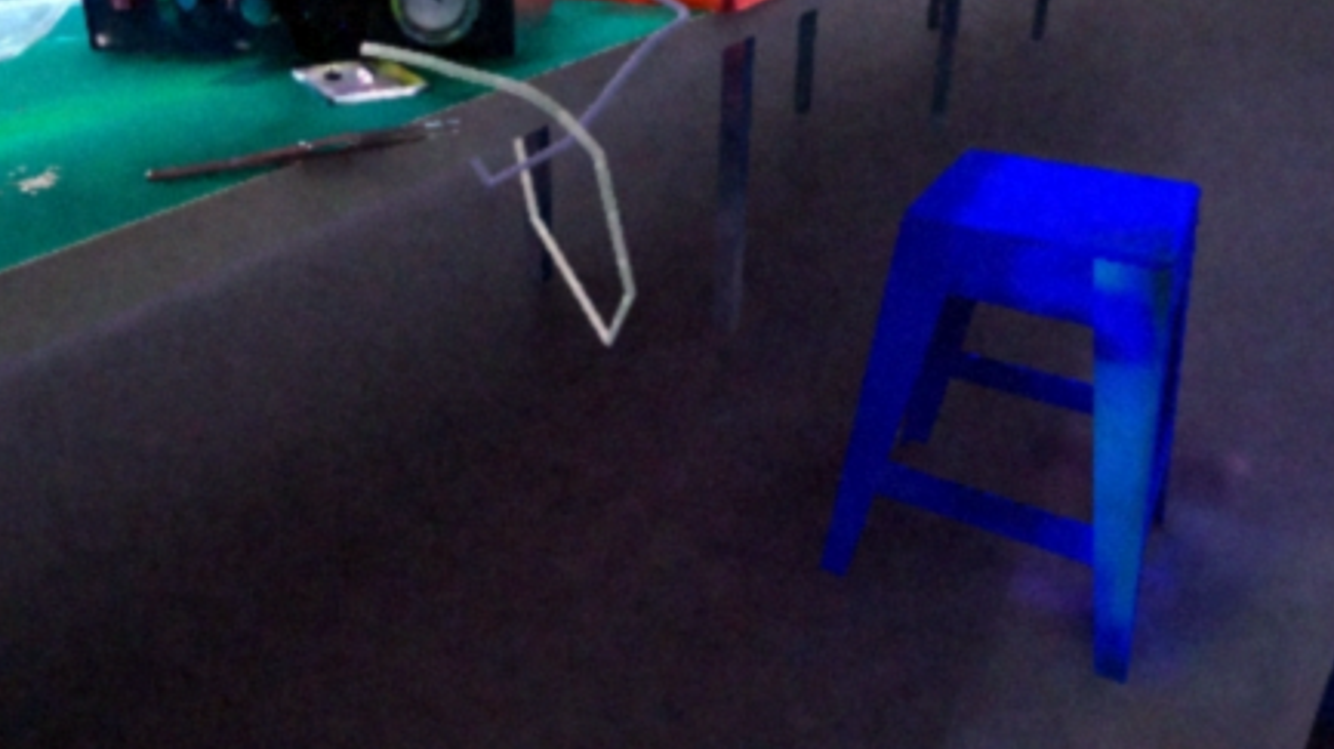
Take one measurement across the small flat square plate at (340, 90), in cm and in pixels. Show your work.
Real size: about 5.4 cm
Opposite edges: (305, 88), (415, 75)
Apparent size = sqrt((415 - 305)^2 + (88 - 75)^2) = 111 px
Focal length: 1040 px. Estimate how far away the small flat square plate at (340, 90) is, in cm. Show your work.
Distance = focal length * real size / apparent size = 1040 * 5.4 / 111 = 50.6 cm
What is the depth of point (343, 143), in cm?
40.5
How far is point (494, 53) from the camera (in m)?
0.55
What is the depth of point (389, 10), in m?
0.55
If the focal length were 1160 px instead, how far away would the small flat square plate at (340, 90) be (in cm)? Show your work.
Distance = focal length * real size / apparent size = 1160 * 5.4 / 111 = 56.4 cm
